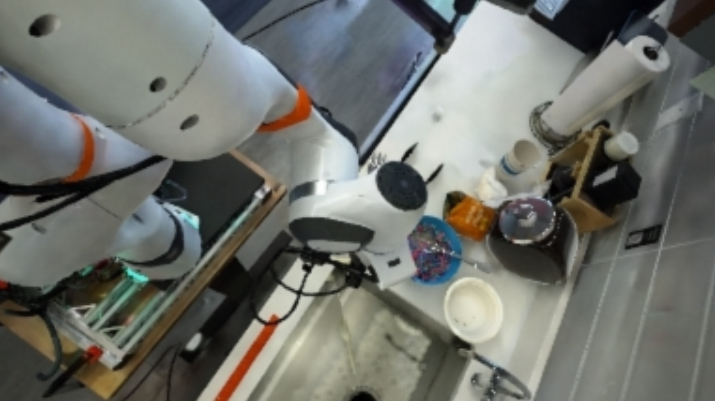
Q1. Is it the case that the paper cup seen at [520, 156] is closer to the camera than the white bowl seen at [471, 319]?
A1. Nope

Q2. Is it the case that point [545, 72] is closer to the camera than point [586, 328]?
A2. Nope

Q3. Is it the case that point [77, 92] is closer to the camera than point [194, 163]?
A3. Yep

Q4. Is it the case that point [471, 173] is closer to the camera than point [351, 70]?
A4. Yep

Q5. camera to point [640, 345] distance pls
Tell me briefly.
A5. 575 millimetres.

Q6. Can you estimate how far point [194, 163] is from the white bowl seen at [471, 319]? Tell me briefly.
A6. Just about 795 millimetres.

